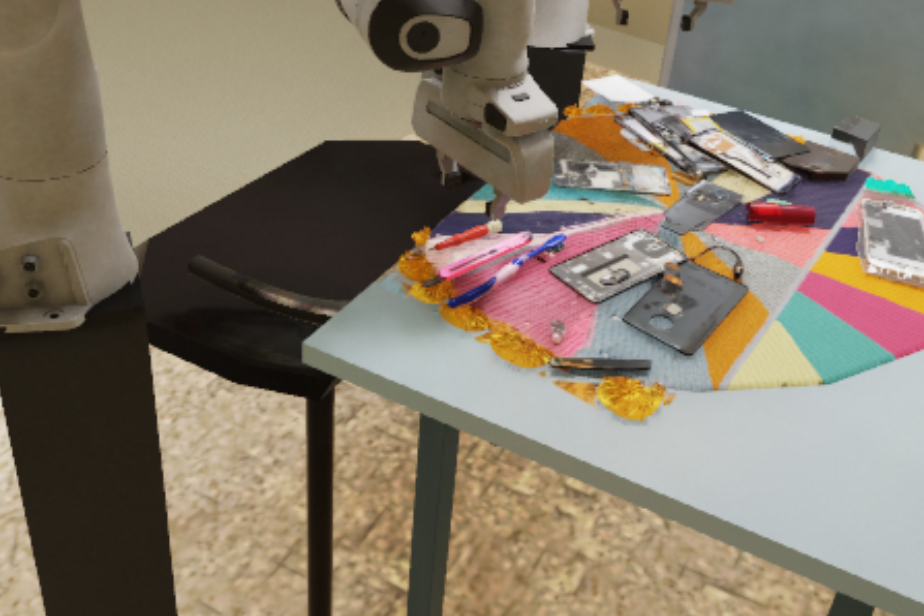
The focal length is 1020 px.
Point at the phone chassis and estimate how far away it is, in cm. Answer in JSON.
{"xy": [774, 174], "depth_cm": 137.9}
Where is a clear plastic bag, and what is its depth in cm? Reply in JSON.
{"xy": [916, 261], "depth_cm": 120.7}
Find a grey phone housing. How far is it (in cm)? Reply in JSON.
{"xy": [600, 263], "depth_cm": 115.3}
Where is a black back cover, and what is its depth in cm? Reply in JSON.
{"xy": [687, 306], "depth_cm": 110.1}
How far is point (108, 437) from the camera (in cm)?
107.5
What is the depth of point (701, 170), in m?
1.363
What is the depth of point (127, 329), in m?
1.018
